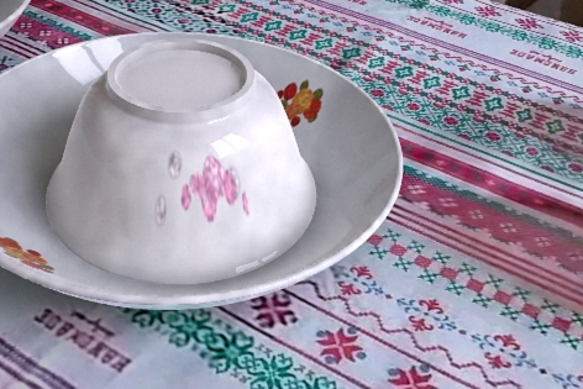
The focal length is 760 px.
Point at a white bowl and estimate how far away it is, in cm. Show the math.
Location: (199, 136)
Edges: (73, 122), (312, 216)
Span in pixels = √((312 − 73)² + (216 − 122)²) = 257 px
Physical span ≈ 9.9 cm
Depth = focal length × physical span ÷ span in pixels = 760 × 9.9 ÷ 257 = 29.3 cm
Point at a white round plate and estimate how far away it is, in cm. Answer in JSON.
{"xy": [20, 132], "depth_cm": 32.2}
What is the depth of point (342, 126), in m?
0.340
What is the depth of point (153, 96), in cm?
27.8
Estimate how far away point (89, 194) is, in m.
0.276
